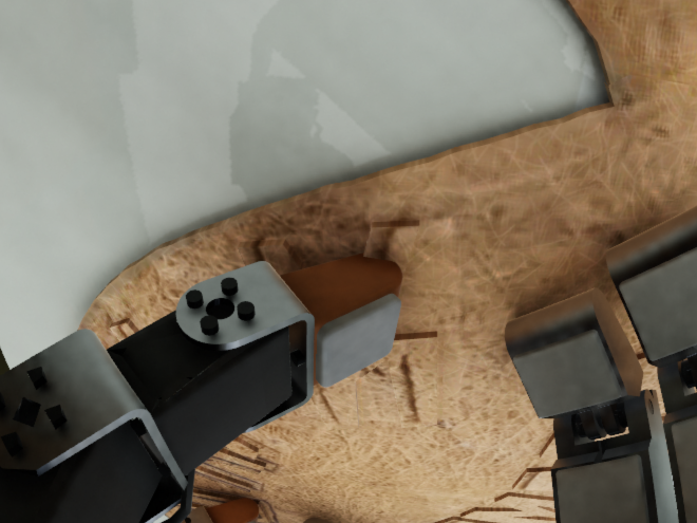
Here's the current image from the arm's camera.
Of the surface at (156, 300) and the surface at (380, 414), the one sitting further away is the surface at (380, 414).
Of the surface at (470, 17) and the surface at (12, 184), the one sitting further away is the surface at (12, 184).
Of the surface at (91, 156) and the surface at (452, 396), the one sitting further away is the surface at (452, 396).
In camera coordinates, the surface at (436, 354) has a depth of 143 mm.
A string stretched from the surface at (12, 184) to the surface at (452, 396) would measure 183 mm.
